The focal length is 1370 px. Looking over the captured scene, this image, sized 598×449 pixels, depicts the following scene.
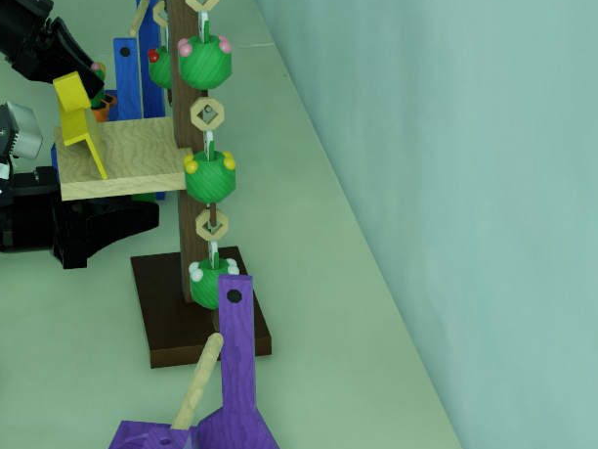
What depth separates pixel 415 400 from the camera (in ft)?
3.524

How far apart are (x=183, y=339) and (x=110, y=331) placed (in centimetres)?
8.3

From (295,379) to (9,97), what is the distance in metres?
0.738

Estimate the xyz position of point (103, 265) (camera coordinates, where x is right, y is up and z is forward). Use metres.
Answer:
(-0.183, -0.038, 1.284)

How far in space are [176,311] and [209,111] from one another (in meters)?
0.250

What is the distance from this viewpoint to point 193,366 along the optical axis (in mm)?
1123

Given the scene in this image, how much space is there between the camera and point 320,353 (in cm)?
113.9

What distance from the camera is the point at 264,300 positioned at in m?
1.220

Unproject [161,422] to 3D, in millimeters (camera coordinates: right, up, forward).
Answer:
(-105, -151, 1051)

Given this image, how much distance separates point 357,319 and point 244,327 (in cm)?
29.5

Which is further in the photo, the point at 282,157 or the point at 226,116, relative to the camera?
the point at 226,116

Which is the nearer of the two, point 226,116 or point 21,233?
point 21,233

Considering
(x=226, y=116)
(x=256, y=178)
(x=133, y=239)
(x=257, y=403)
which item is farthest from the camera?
(x=226, y=116)

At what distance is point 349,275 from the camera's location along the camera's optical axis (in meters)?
1.261

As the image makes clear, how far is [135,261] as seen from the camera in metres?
1.251

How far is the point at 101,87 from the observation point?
1.390 metres

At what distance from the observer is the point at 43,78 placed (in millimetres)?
1366

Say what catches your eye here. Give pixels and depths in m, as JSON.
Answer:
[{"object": "purple holder", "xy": [237, 426], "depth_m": 0.942}, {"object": "green toy", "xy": [211, 175], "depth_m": 0.992}]
